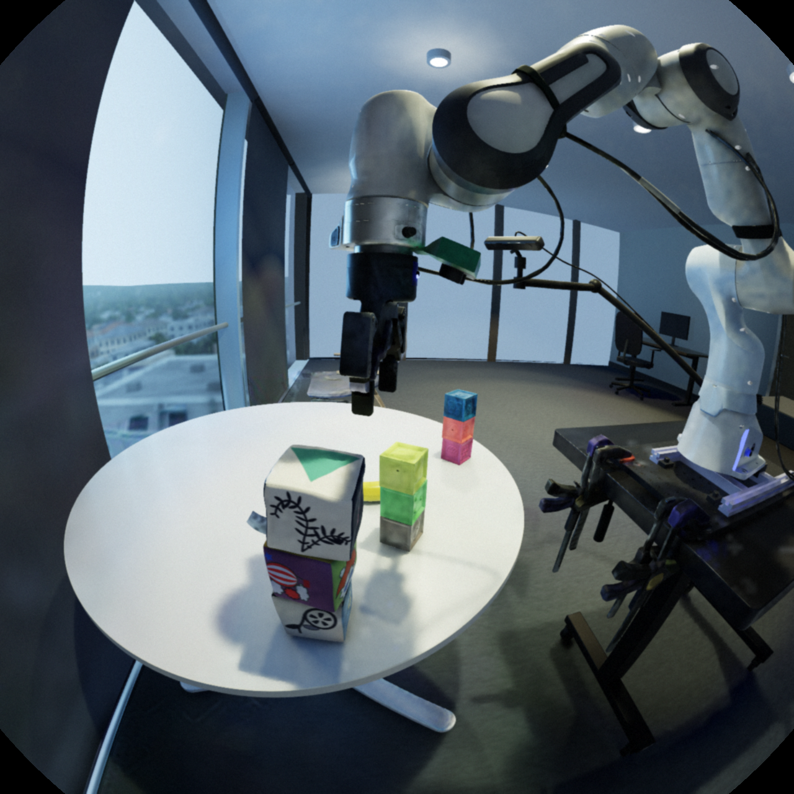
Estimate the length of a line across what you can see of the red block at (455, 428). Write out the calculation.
Physical size ≈ 7.4 cm
Opposite edges: (442, 427), (473, 430)
Size in the image = √((473 − 442)² + (430 − 427)²) = 31 px
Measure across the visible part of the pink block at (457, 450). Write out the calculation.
Physical size ≈ 7.4 cm
Opposite edges: (441, 449), (471, 451)
Size in the image = √((471 − 441)² + (451 − 449)²) = 30 px
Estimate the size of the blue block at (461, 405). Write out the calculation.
Physical size ≈ 7.6 cm
Opposite edges: (444, 403), (476, 407)
Size in the image = √((476 − 444)² + (407 − 403)²) = 32 px
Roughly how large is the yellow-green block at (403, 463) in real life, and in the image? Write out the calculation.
Physical size ≈ 7.3 cm
Opposite edges: (397, 491), (408, 444)
Size in the image = √((408 − 397)² + (491 − 444)²) = 48 px
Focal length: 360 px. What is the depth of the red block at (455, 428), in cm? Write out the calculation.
Depth = focal length × physical size ÷ size in the image = 360 × 7.4 ÷ 31 = 85.9 cm
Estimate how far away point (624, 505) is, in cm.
50.1
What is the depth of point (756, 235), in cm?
29.4
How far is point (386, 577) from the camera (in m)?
0.467
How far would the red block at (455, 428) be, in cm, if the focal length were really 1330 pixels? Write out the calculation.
Depth = focal length × physical size ÷ size in the image = 1330 × 7.4 ÷ 31 = 317.5 cm
